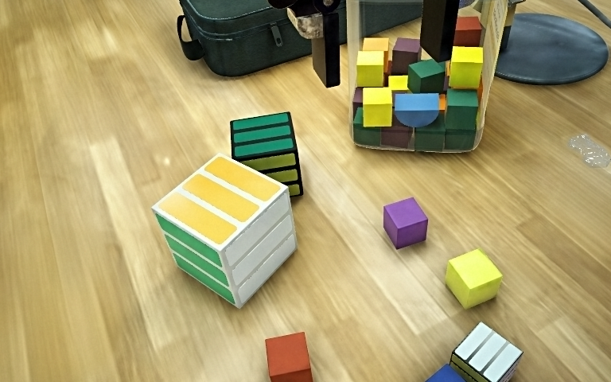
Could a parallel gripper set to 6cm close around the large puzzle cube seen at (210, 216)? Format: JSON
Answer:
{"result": false}
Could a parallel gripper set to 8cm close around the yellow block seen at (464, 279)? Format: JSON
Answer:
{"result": true}
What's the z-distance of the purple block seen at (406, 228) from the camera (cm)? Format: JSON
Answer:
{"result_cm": 38.3}
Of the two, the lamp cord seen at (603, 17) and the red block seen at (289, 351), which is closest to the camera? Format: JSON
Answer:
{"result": "red block"}
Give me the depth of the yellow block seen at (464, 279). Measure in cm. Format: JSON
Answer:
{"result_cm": 34.4}
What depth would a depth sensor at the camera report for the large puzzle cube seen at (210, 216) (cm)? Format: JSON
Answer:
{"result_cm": 34.6}
